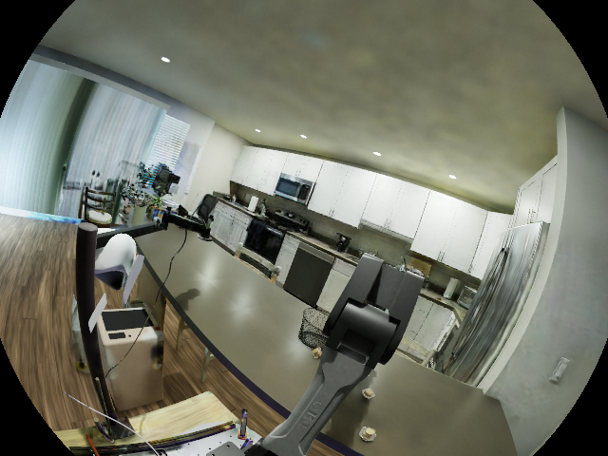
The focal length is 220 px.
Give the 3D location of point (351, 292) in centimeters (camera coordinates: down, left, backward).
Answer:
(7.7, -5.8, -25.7)

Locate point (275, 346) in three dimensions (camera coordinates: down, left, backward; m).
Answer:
(0.411, 0.101, -0.695)

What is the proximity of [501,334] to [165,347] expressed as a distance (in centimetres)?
221.3

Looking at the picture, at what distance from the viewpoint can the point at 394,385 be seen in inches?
24.85

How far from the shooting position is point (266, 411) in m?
1.17

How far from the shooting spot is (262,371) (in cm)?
54.6

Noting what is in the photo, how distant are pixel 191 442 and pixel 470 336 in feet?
4.97

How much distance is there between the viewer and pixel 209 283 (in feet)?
3.12

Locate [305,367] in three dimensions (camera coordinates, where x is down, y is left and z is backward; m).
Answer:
(0.456, -0.005, -0.632)

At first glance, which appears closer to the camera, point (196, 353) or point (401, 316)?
point (401, 316)

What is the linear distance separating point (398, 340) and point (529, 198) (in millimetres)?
1792

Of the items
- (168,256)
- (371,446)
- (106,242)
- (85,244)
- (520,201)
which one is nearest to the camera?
(85,244)

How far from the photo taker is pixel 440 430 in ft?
1.29

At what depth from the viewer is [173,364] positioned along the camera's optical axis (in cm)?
123.8

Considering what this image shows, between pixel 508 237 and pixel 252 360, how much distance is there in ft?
5.30

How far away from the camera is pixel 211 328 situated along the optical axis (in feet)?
2.13

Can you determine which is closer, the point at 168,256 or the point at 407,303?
the point at 407,303

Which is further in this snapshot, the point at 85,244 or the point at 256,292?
the point at 256,292

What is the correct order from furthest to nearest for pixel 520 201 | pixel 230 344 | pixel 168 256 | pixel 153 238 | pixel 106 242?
pixel 520 201 > pixel 153 238 > pixel 168 256 > pixel 230 344 > pixel 106 242

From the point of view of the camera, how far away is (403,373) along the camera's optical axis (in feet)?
2.35

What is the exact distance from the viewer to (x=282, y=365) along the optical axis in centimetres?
60.7

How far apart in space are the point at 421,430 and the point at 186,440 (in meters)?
0.66

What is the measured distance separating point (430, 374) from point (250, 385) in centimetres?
78.8
